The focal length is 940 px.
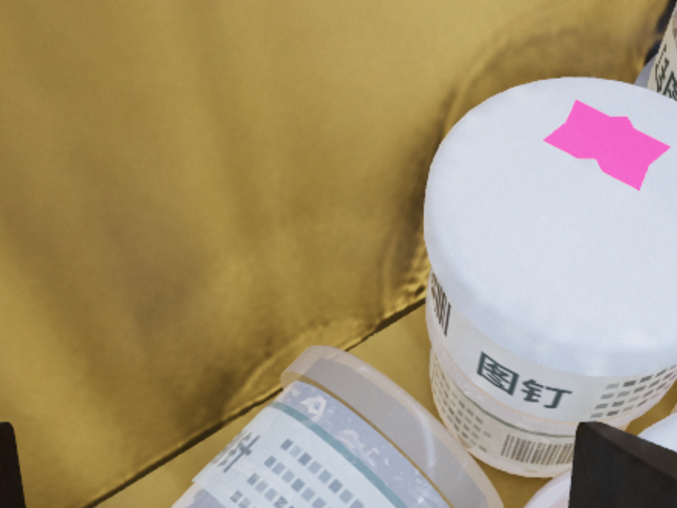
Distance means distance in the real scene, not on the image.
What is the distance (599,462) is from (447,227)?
0.204 feet

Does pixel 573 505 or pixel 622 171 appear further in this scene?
pixel 622 171

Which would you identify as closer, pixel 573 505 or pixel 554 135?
pixel 573 505

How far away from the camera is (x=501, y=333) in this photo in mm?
150

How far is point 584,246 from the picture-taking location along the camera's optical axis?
0.153 meters

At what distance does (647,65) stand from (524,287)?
0.092 metres

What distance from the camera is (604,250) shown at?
0.499 feet

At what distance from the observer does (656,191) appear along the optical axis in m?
0.158

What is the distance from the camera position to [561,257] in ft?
0.497

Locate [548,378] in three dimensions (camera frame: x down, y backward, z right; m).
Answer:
(0.021, -0.159, 0.036)

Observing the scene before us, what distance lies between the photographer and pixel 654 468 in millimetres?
84

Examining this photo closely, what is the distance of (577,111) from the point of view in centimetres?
16.8

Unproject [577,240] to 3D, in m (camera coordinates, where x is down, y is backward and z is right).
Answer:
(-0.002, -0.153, 0.039)

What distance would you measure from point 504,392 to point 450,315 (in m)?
0.017

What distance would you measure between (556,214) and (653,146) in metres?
0.023

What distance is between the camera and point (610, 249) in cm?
15.2

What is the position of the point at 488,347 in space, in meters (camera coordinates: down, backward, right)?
(0.016, -0.162, 0.026)

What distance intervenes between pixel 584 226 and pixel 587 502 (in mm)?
61

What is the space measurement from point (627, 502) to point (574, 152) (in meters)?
0.084

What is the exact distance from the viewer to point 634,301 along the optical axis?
14.7 centimetres

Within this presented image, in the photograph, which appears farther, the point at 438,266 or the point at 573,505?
the point at 438,266
